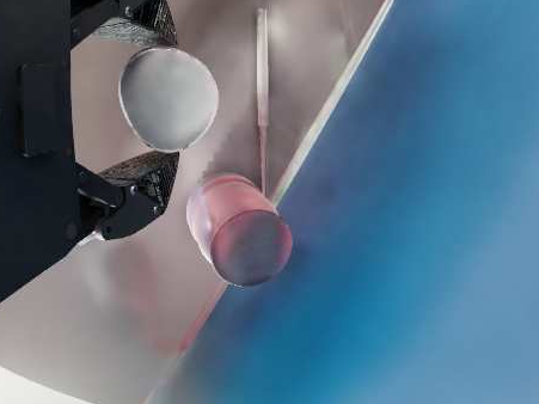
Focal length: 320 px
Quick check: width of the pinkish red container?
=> roughly 2.5 in
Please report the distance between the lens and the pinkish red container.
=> roughly 8.3 in
